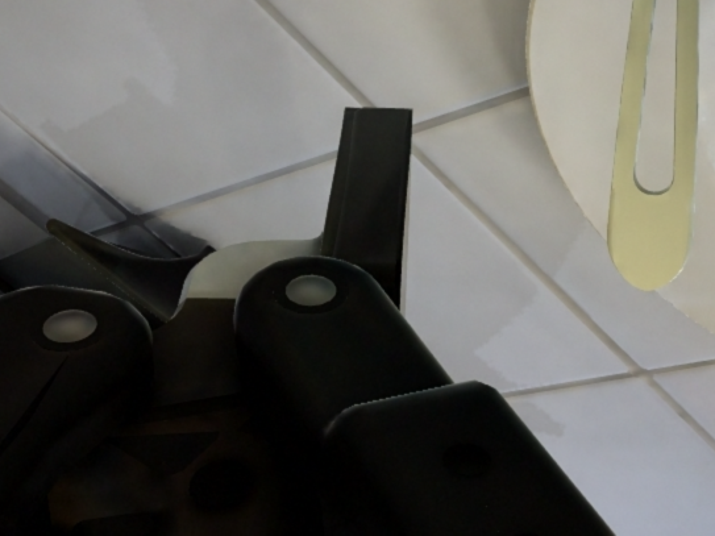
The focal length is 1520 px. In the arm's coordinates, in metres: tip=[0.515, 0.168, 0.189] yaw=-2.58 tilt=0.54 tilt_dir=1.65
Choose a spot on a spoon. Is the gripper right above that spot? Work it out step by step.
Spoon: at (647, 260)
Spot straight below the gripper: above the picture
Gap right in the picture ≈ 0.001 m
Gap up in the picture ≈ -0.053 m
Picture right, in the arm's axes = (cos(yaw), sin(yaw)) = (cos(-2.58), sin(-2.58)) = (-0.846, -0.533)
Picture up, in the arm's axes = (-sin(yaw), cos(yaw)) = (0.533, -0.846)
Move = gap right × picture right + gap up × picture up = 0.001 × (-0.846, -0.533) + (-0.053) × (0.533, -0.846) = (-0.029, 0.044) m
Target = tip + move = (0.515, 0.168) + (-0.029, 0.044) = (0.486, 0.212) m
Length of the move = √((-0.029)² + 0.044²) = 0.053 m
Lined up (within 0.02 m)? 0.053 ≥ 0.02, so no
